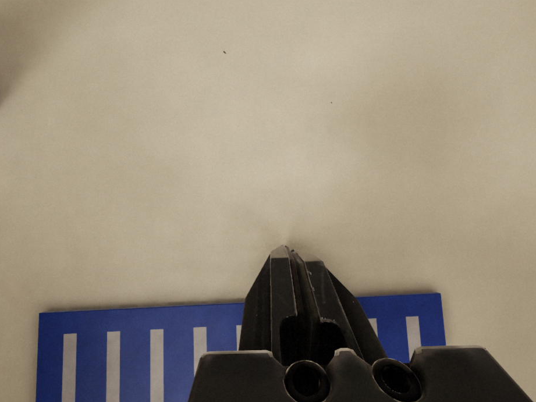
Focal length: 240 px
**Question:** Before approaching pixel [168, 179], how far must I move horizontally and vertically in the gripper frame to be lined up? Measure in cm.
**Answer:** Left: 6.0 cm, up: 2.9 cm.

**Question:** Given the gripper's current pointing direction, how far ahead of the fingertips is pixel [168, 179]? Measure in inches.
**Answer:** 1.1 in.

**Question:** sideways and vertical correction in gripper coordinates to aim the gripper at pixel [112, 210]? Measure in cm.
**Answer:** Left: 8.7 cm, up: 1.5 cm.

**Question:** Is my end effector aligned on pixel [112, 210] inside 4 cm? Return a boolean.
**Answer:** False

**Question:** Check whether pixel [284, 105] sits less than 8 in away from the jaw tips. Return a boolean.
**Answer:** True

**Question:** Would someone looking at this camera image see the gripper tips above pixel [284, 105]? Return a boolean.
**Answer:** False.

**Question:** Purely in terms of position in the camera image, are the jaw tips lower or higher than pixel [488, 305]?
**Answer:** Higher.

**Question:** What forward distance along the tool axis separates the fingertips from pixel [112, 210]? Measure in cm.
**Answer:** 2.0 cm.

